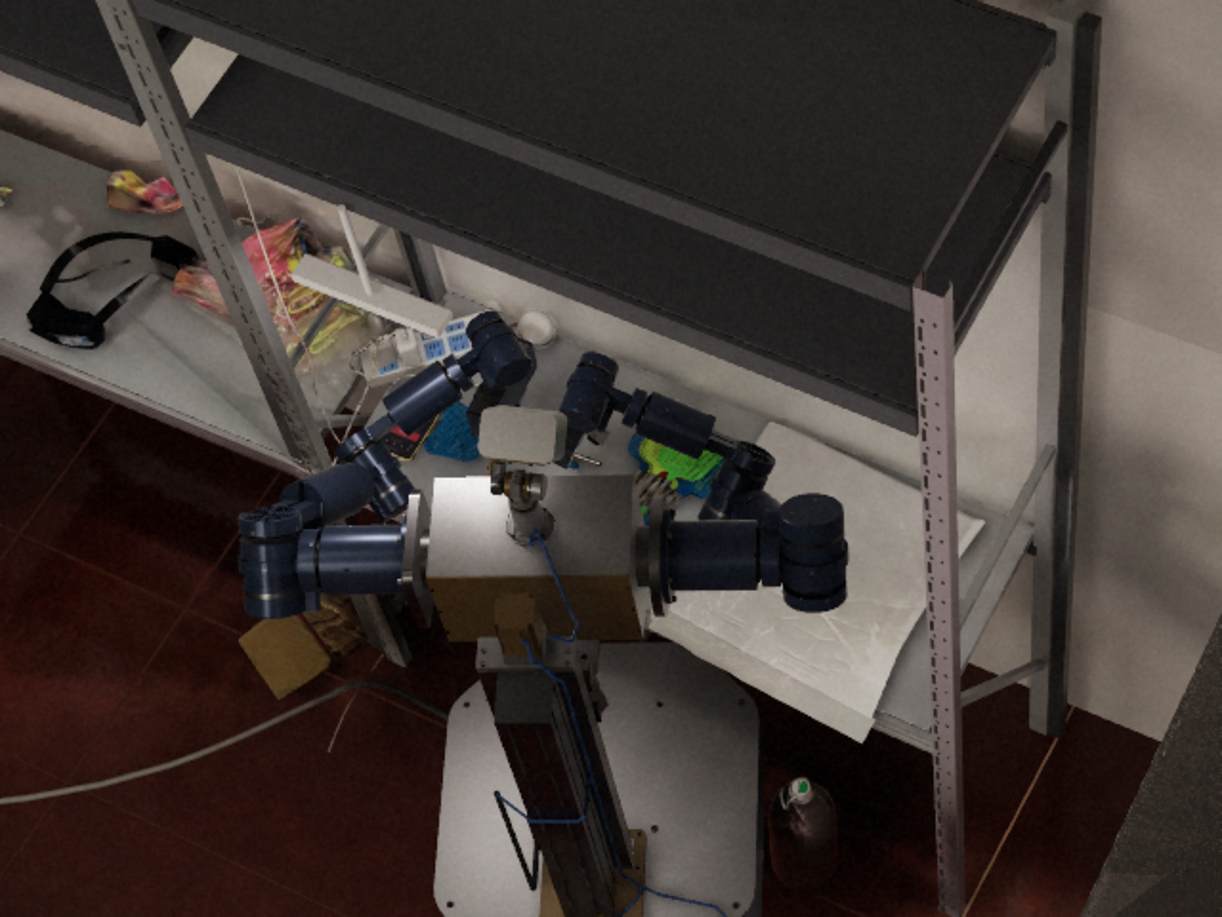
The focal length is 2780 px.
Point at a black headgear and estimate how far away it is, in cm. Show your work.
Position in the image: (56, 325)
Edges: (39, 336), (151, 237)
Apparent span = √((151 - 39)² + (336 - 237)²) = 149 px
Real span ≈ 26.4 cm
Depth = focal length · real span / apparent span = 2780 · 26.4 / 149 = 492.6 cm
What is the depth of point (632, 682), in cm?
476.4
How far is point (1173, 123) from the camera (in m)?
3.51
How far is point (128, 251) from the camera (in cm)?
495.4
